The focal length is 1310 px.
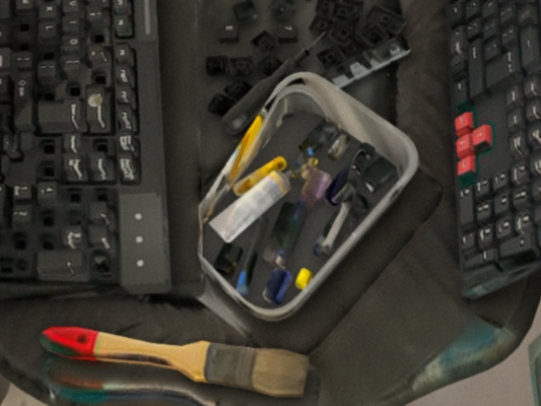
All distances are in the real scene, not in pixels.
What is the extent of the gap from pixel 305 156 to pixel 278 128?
0.124 ft

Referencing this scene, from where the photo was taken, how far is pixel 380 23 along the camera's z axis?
41.06 inches

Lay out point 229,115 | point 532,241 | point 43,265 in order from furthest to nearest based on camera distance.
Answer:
point 229,115 > point 43,265 > point 532,241

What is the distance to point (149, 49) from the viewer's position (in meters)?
1.026

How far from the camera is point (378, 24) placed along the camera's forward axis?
1030mm

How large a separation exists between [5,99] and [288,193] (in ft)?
0.763

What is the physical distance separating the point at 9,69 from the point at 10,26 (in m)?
0.040

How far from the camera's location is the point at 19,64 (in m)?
1.020

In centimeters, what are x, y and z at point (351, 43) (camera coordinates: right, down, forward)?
(6.4, -12.6, 103.6)

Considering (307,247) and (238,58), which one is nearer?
(307,247)

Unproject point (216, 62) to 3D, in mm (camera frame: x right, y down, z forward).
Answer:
(-42, -110, 1029)

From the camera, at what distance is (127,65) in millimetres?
1013

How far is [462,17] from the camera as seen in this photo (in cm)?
101.1

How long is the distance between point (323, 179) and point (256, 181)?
4.9 centimetres

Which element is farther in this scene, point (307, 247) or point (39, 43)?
point (39, 43)

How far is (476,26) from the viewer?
99.1cm

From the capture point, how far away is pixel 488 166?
36.85 inches

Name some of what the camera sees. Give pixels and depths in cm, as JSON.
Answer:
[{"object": "black keyboard", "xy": [83, 178], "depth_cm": 97.1}, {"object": "loose keycap", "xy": [245, 70], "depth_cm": 102.6}, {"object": "paint brush", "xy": [208, 367], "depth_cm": 89.8}, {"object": "long screwdriver", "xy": [239, 112], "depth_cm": 99.1}]
